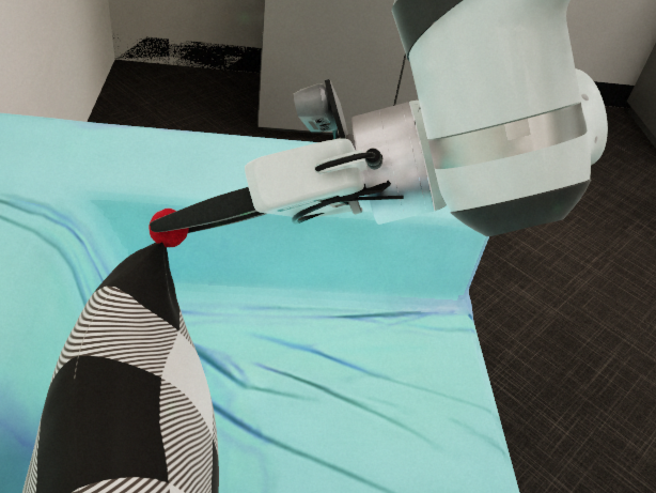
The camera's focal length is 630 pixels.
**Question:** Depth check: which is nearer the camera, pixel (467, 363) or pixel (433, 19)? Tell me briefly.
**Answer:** Pixel (433, 19) is closer to the camera.

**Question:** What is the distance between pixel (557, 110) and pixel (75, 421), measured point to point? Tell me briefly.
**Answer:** About 35 cm apart.

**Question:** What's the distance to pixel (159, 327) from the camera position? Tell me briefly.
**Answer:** That's 49 cm.

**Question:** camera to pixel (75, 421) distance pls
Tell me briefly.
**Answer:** Looks like 41 cm.

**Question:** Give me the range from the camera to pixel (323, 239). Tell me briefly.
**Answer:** Estimated at 94 cm.

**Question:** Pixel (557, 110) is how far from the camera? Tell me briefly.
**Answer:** Roughly 36 cm.

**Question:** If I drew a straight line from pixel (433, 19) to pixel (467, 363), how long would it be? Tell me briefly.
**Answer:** I get 69 cm.

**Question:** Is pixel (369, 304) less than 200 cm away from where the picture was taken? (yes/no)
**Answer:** yes

